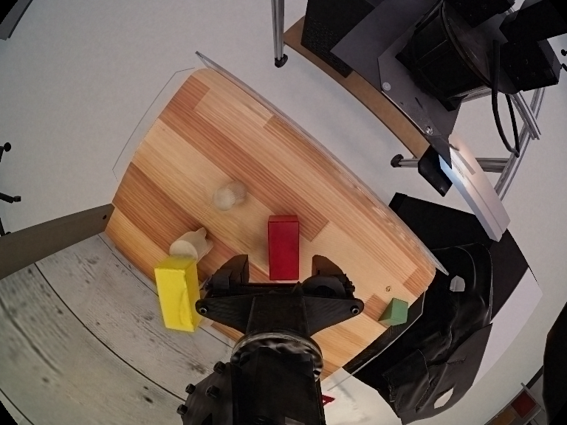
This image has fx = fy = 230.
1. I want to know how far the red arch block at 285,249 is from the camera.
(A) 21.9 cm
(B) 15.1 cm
A
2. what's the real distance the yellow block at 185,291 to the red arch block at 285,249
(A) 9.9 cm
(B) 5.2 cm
A
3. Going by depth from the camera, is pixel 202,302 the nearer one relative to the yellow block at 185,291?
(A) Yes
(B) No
A
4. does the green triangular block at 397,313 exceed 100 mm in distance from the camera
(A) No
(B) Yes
B
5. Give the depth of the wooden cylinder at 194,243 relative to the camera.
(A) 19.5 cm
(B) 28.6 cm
A
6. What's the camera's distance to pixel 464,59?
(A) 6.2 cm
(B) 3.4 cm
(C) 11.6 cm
C
